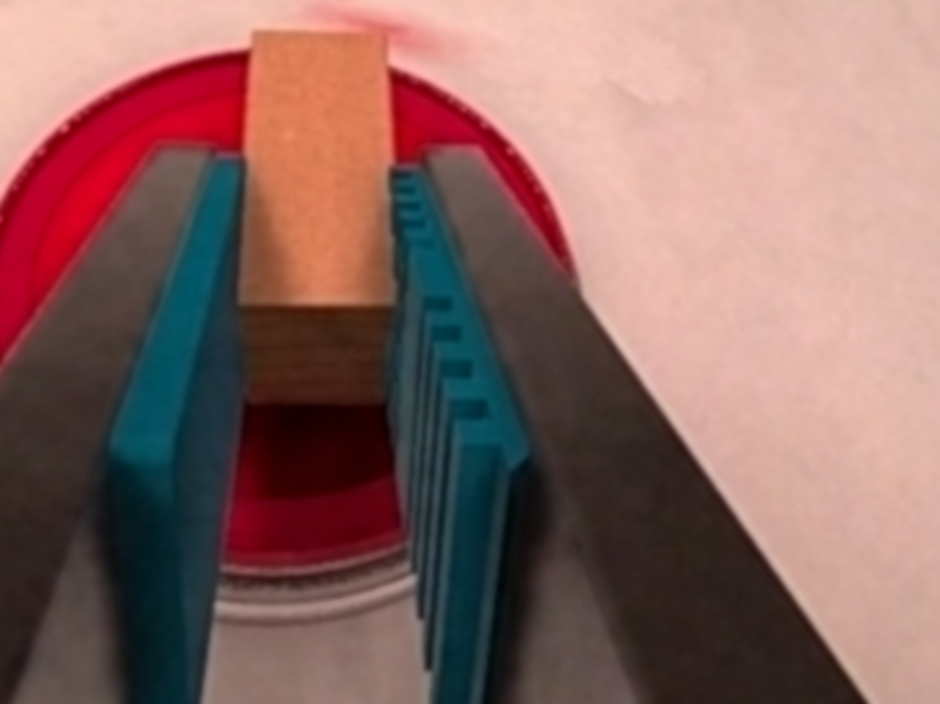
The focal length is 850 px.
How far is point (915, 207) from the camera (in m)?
0.140
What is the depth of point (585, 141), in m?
0.144
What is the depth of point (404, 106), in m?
0.126
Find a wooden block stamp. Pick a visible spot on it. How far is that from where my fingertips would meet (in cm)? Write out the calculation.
Where the fingertips would meet: pixel (317, 254), depth ~ 8.7 cm
Wooden block stamp: pixel (335, 120), depth ~ 8.6 cm
Ahead = object depth - fingertip depth = 8.6 - 8.7 = -0.1 cm
Right of the fingertips ~ 0.2 cm
Down from the fingertips ~ -1.4 cm
Total distance = sqrt(ahead**2 + right**2 + down**2) = sqrt((-0.1)**2 + 0.2**2 + (-1.4)**2) = 1.4 cm
